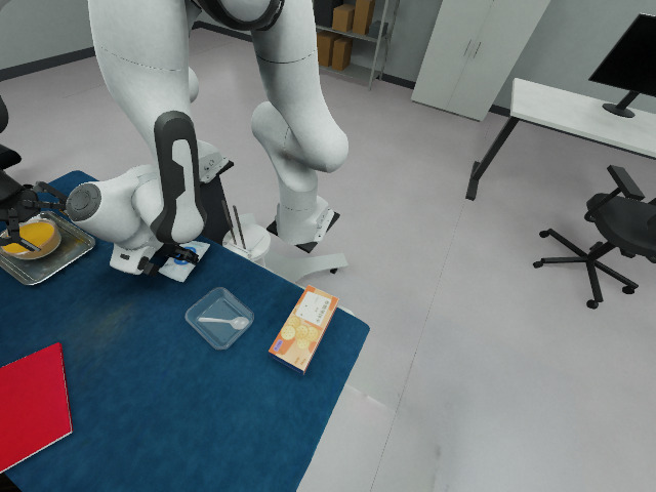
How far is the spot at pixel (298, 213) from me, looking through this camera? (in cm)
76.5 cm
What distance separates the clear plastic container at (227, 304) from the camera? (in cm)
71.3 cm
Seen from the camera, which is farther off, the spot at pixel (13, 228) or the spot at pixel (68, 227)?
the spot at pixel (68, 227)
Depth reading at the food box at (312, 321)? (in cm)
65.8 cm
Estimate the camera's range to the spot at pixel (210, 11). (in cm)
31.3 cm
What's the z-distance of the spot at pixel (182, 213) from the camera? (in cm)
47.9 cm
